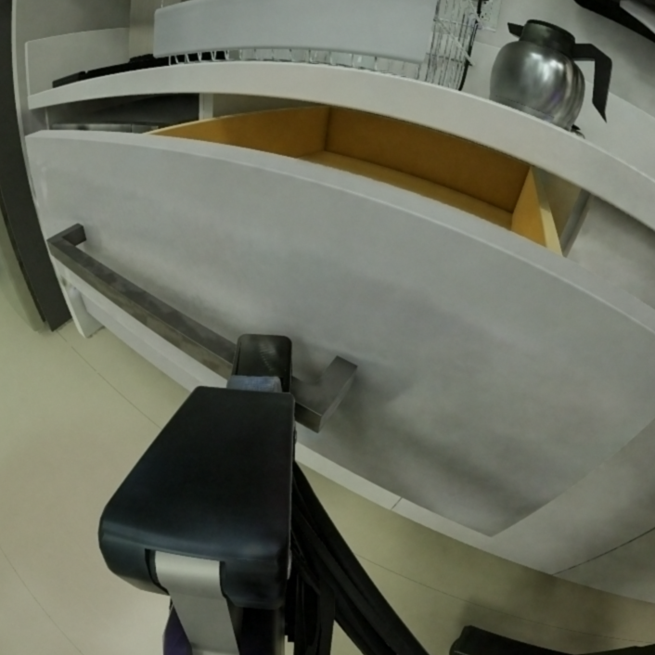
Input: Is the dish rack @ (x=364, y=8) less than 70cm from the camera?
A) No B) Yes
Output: B
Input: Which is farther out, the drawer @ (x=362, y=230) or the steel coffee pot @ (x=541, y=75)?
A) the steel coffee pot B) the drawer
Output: A
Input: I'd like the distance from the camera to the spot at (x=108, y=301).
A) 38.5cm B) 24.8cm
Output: B
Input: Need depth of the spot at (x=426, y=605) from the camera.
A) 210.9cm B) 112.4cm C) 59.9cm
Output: C
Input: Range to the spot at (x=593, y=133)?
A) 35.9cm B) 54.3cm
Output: B
